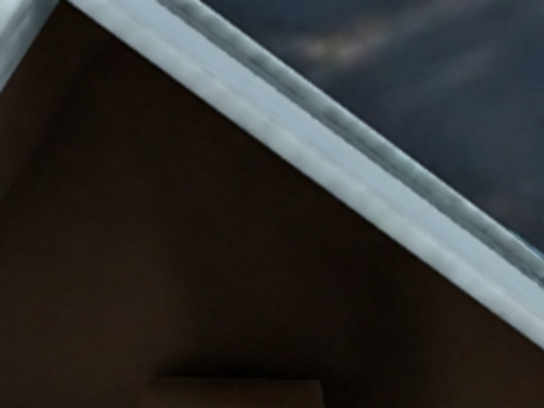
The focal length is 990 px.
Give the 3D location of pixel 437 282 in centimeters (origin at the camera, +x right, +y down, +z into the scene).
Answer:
(2.7, 1.3, 16.4)

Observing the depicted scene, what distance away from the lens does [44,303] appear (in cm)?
16.4

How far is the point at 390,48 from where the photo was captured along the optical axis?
0.167 m

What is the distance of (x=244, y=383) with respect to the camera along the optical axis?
0.534 feet

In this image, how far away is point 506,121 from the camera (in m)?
0.169

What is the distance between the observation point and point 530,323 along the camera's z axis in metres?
0.093

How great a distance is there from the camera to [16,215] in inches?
6.38

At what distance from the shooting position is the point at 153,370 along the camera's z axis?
6.55 inches

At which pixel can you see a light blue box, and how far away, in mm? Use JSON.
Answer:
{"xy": [190, 7], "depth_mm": 133}

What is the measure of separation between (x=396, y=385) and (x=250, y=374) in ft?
0.082

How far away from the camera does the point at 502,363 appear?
0.546 feet

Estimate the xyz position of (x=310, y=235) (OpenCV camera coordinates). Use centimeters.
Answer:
(0.6, 0.5, 16.3)

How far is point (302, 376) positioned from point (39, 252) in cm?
4.9
